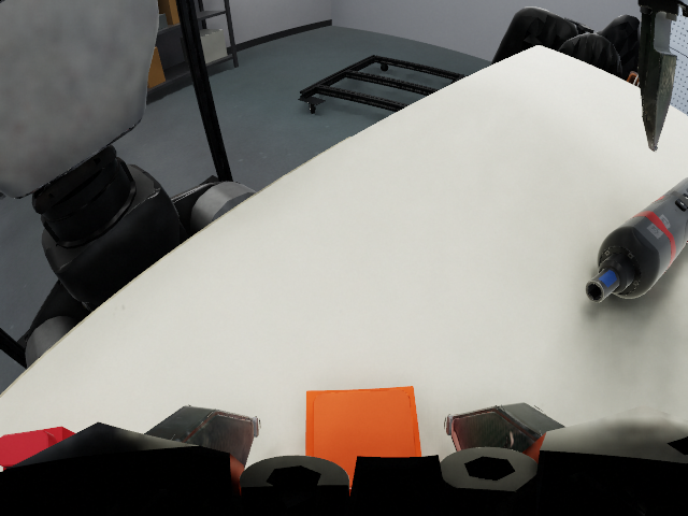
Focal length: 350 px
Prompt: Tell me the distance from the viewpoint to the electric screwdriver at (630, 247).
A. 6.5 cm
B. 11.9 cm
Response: B

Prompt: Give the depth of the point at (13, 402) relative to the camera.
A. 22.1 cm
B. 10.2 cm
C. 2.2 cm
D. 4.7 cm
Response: B

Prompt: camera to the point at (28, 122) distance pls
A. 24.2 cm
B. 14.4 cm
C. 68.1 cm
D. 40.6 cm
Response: B

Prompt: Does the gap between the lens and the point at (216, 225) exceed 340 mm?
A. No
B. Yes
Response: A

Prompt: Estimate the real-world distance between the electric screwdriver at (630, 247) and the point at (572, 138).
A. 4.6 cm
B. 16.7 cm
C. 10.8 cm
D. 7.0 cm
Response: B

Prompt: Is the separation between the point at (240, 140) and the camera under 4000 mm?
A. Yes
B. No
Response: A

